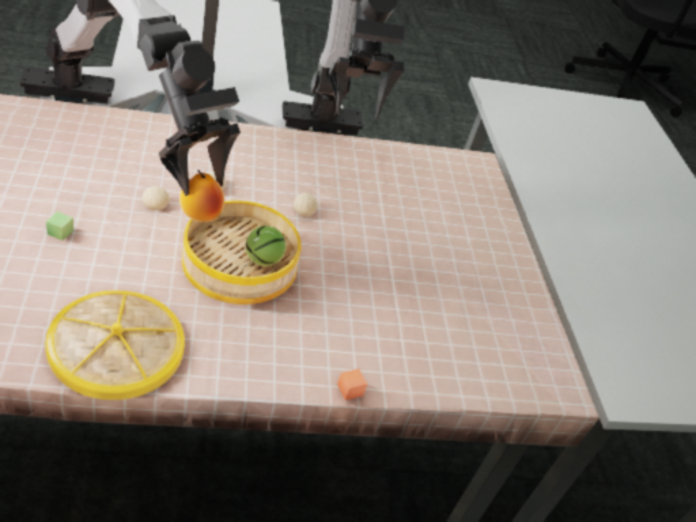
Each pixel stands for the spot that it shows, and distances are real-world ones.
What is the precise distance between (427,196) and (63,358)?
890 millimetres

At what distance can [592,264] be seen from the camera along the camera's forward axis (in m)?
1.726

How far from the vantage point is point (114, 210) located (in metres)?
1.511

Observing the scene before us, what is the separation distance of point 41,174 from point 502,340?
0.970 metres

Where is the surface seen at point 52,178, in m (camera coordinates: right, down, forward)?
(-0.592, -0.165, 1.539)

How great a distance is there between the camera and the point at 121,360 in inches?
48.36

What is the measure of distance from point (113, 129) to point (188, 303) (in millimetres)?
537

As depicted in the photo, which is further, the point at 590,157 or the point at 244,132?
the point at 590,157

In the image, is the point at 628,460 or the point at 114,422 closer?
the point at 114,422

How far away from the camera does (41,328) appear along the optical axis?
1.273 metres

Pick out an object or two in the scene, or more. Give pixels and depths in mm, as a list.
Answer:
- orange toy pear (208,193): 1331 mm
- white bun (154,193): 1517 mm
- green cube (59,227): 1403 mm
- yellow rimmed bamboo steamer lid (90,352): 1220 mm
- green toy watermelon (257,245): 1400 mm
- orange cube (350,381): 1286 mm

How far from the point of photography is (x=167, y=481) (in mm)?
1936

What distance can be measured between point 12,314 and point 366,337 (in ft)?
1.996

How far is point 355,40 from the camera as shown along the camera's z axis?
145.0 cm

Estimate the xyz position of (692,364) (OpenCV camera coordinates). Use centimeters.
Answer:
(69.8, 21.1, 155.7)

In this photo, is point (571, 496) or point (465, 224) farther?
point (571, 496)

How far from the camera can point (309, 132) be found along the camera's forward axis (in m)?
1.848

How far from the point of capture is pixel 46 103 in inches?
67.38
